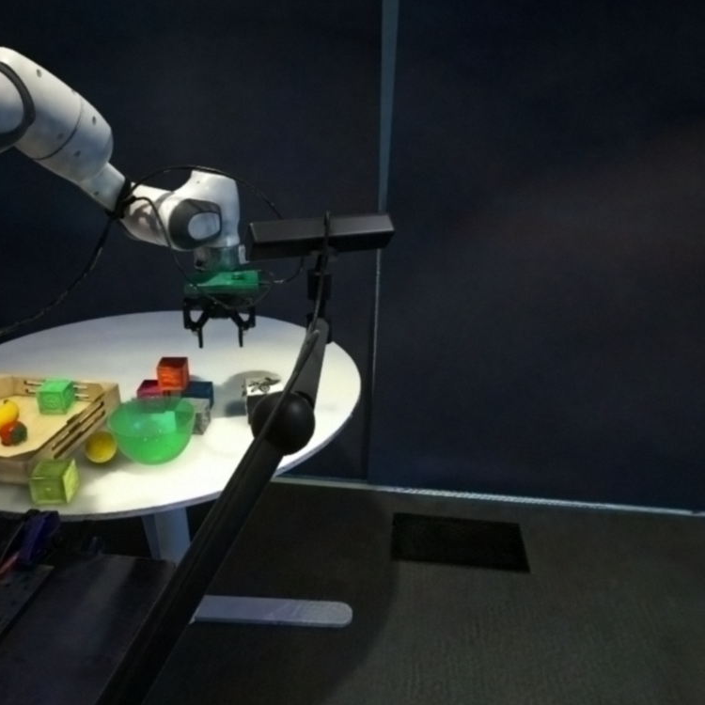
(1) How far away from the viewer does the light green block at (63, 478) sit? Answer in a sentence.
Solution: The light green block at (63, 478) has a depth from the camera of 0.91 m.
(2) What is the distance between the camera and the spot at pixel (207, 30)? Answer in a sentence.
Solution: The estimated depth of the spot at pixel (207, 30) from the camera is 1.65 m.
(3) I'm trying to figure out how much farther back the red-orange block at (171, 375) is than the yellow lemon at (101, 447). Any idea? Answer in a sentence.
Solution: The camera's distance to the red-orange block at (171, 375) is greater than its distance to the yellow lemon at (101, 447) by 0.17 m.
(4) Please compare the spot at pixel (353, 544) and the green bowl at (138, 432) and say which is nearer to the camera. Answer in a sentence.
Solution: Comparing the spot at pixel (353, 544) with the green bowl at (138, 432), the nearer to the camera is the green bowl at (138, 432).
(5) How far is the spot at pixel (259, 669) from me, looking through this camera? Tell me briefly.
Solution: The spot at pixel (259, 669) sits 1.48 m from the camera.
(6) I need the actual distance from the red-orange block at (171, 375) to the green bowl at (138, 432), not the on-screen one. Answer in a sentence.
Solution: As the crow flies, the red-orange block at (171, 375) to the green bowl at (138, 432) is 0.14 m.
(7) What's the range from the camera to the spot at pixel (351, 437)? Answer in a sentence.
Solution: The spot at pixel (351, 437) lies at roughly 2.14 m from the camera.
